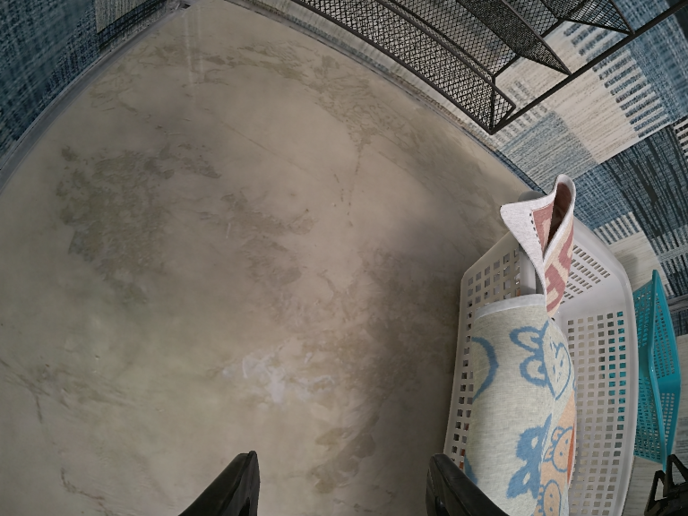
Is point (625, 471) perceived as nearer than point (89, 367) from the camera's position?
No

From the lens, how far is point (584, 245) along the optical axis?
0.843ft

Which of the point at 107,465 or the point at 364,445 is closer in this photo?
the point at 107,465

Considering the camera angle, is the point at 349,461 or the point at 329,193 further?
the point at 329,193

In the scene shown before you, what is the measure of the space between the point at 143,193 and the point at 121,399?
5.53 inches

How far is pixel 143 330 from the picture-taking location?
0.174 m

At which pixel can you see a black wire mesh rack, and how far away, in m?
(386, 52), 0.238 m

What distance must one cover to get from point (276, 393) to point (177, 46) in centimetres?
32.5

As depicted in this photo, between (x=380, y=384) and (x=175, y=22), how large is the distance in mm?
406

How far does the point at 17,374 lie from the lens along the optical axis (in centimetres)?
12.2

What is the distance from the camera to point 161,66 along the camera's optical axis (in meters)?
0.229

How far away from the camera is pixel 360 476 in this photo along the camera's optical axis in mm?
202

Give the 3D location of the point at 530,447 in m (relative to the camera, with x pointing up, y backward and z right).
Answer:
(-0.092, -0.120, 0.091)

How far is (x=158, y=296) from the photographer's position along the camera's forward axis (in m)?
0.184

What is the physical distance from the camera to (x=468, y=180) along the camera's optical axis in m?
0.354

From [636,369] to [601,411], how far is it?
0.665 feet

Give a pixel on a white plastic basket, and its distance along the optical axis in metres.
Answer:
(619, 290), 0.294 metres

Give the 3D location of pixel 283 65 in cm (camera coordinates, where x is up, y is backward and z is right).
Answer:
(19.7, -28.8, -6.2)

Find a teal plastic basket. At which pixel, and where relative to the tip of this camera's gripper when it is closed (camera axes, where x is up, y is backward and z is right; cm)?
(644, 385), offset (-13.0, -23.3, 46.4)

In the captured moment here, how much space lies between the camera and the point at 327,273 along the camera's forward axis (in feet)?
0.789
